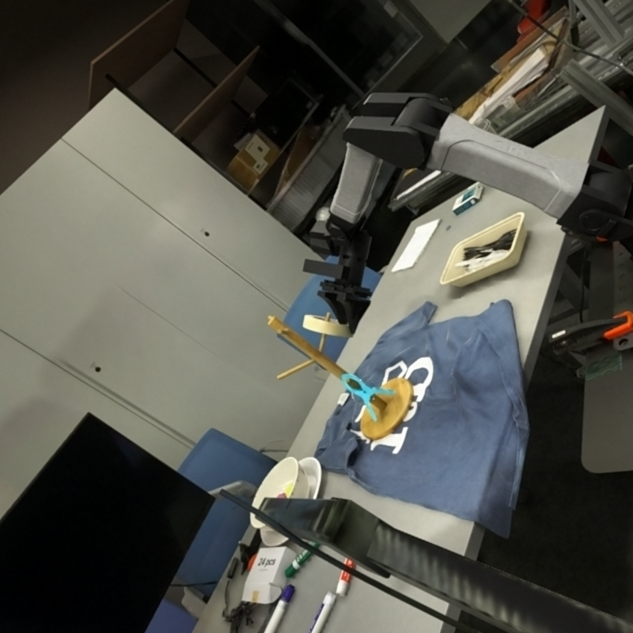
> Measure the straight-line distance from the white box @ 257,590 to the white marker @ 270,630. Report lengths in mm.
102 millimetres
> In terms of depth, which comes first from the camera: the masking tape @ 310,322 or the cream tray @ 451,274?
the masking tape
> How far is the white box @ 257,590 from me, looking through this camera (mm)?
981 millimetres
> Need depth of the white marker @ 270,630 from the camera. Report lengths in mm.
888 millimetres
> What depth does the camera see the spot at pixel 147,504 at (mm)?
1041 millimetres
